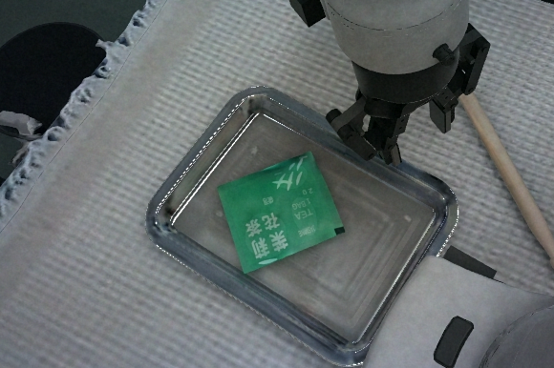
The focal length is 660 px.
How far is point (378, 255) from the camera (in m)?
0.602
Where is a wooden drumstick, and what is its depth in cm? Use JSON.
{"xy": [517, 184], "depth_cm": 60.3}
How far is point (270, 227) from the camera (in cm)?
61.6
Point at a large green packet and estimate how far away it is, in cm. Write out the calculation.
Location: (297, 200)
Edges: (230, 230), (329, 192)
Apparent size = √((329 - 230)² + (230 - 192)²) = 106 px
True size ≈ 10.0 cm
Distance = focal length × true size / apparent size = 660 × 10.0 / 106 = 62.3 cm
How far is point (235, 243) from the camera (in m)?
0.616
